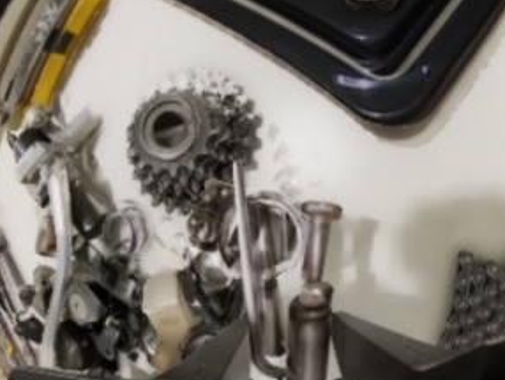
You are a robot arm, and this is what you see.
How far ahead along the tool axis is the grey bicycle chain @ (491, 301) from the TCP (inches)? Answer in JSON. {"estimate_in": 1.0}
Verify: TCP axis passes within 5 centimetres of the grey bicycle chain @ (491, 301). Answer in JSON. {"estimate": false}
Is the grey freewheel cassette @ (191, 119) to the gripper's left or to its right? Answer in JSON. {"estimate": "left"}
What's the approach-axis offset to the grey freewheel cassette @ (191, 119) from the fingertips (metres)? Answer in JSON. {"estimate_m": 0.068}
